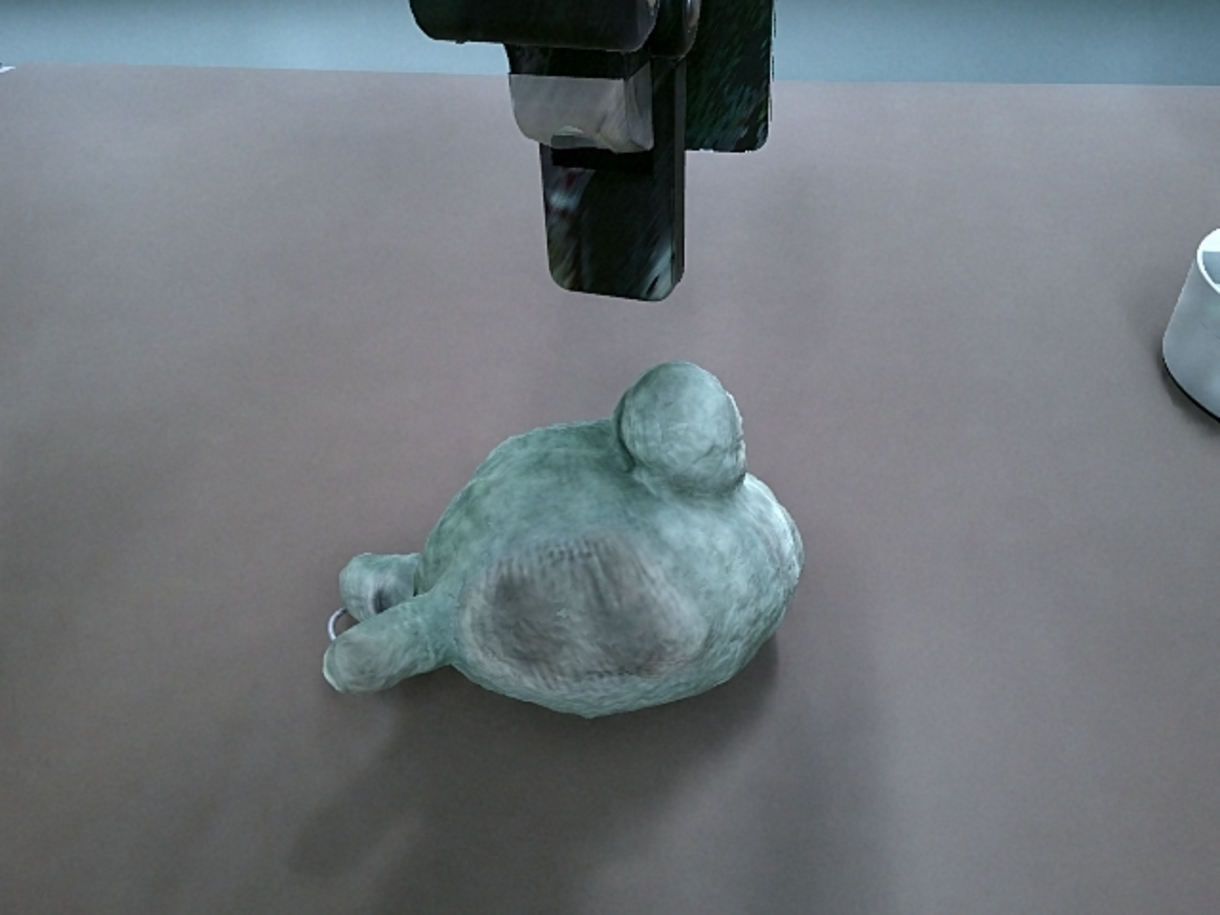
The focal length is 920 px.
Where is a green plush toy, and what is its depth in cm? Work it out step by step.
Location: (698, 549)
Edges: (345, 693), (766, 486)
Apparent size = √((766 − 345)² + (693 − 486)²) = 469 px
Actual size ≈ 10.5 cm
Depth = focal length × actual size / apparent size = 920 × 10.5 / 469 = 20.6 cm
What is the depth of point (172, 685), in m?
0.237
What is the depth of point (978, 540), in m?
0.270
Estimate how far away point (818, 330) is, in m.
0.366
